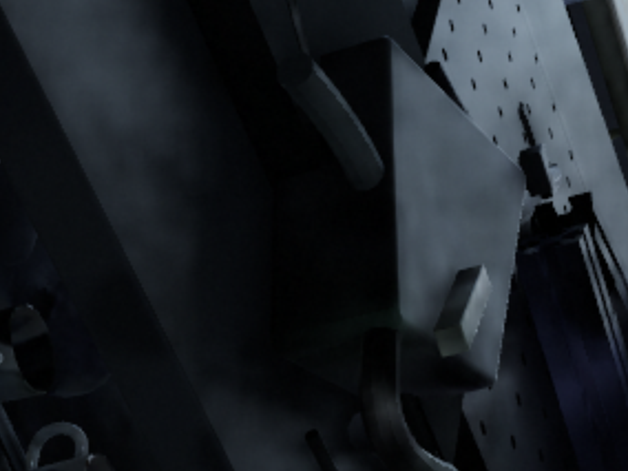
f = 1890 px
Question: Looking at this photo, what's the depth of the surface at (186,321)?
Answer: Approximately 435 millimetres.

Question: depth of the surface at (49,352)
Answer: Approximately 1972 millimetres.

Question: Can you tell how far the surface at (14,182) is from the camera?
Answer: Approximately 407 millimetres.

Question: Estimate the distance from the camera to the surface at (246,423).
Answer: Approximately 454 millimetres.

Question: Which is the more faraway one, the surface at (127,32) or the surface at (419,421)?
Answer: The surface at (419,421).

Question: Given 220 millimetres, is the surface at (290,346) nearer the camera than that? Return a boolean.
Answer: False

